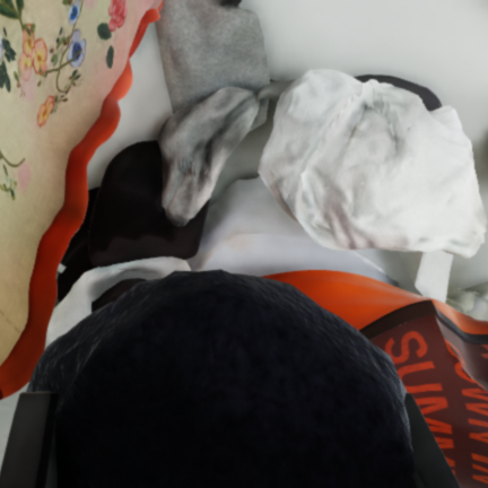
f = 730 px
I need the width of the crumpled grey cloth @ (209, 127). Report lengths in inches. Use a full sentence.
A gripper closing on the crumpled grey cloth @ (209, 127) needs an opening of about 2.3 in.

Figure out whether the white crumpled cloth @ (336, 125) or the crumpled grey cloth @ (209, 127) is nearer the camera. Use a full sentence.
Looking at the crumpled grey cloth @ (209, 127) and the white crumpled cloth @ (336, 125), what sits nearer the lens is the white crumpled cloth.

what is distance between the crumpled grey cloth @ (209, 127) and the white crumpled cloth @ (336, 125)
Report lengths in inches. Use a full sentence.
In the real scene, the crumpled grey cloth @ (209, 127) and the white crumpled cloth @ (336, 125) are separated by 4.4 in, point to point.

Is the crumpled grey cloth @ (209, 127) or the white crumpled cloth @ (336, 125) the larger object? Use a full sentence.
Setting the white crumpled cloth @ (336, 125) against the crumpled grey cloth @ (209, 127), the bigger one is the white crumpled cloth.

